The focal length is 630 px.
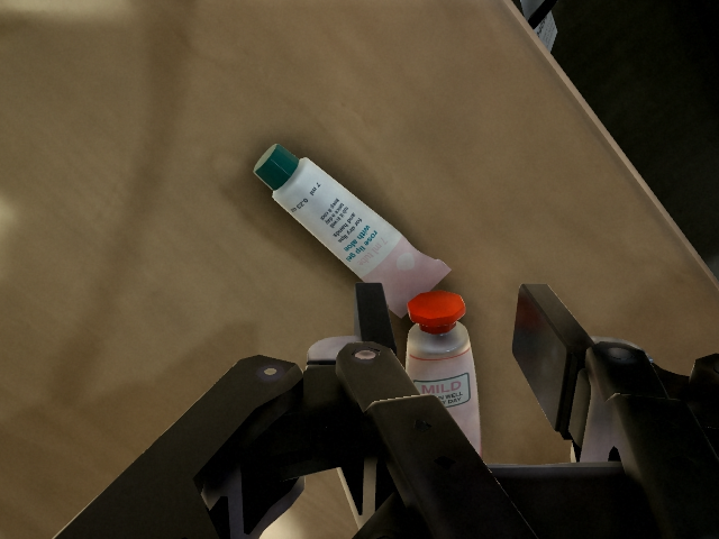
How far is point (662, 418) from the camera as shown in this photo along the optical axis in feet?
0.320

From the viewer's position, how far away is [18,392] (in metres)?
0.216

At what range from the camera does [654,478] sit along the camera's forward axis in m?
0.084

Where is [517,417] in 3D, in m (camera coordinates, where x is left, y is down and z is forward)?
(-0.057, 0.054, 0.230)

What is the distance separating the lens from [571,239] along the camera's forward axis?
0.670 ft

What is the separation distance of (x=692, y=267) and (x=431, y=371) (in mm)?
93

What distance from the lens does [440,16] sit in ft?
0.580

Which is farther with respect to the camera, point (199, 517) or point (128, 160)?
point (128, 160)

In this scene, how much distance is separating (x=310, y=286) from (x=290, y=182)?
42 millimetres

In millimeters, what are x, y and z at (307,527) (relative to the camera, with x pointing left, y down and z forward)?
(20, 100, 245)

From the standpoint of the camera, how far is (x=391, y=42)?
0.586ft

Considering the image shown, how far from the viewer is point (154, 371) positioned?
0.215 m

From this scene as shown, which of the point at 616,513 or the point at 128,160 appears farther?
the point at 128,160

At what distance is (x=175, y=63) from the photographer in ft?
0.584

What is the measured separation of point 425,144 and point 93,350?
0.129 m

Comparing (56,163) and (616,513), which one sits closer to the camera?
(616,513)

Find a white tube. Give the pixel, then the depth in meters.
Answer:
(355, 226), 0.186 meters

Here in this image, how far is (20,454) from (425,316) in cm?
15.5
